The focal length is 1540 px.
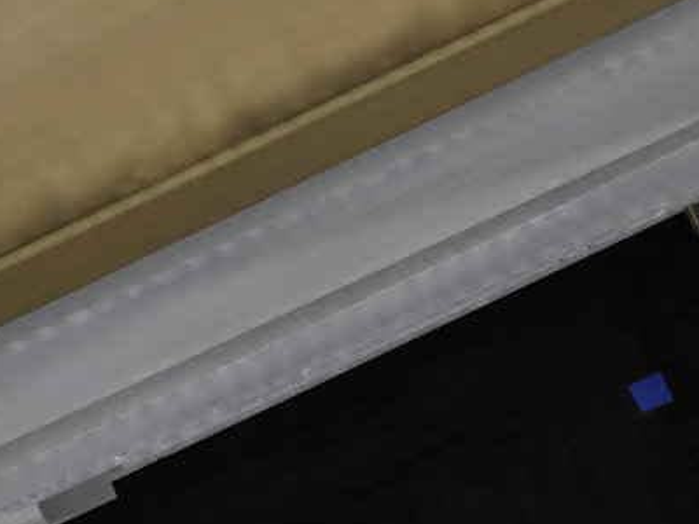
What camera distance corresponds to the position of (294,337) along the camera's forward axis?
37.0 cm

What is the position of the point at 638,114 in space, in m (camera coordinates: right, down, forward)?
(0.054, -0.027, 0.283)

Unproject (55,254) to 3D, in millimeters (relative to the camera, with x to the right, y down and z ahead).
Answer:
(-35, -1, 186)

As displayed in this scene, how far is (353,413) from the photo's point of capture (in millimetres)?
1028

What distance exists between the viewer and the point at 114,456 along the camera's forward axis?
50.0 cm

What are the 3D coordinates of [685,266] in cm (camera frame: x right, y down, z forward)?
(22.5, 0.3, 101.9)

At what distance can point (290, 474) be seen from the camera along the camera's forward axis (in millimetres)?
1028

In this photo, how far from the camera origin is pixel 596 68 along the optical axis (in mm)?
213

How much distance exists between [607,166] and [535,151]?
0.300 feet

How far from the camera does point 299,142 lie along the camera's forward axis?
188mm

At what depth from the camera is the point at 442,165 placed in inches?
9.19

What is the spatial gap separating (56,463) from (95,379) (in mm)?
113

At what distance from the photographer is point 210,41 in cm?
17.8

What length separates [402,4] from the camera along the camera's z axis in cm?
17.7
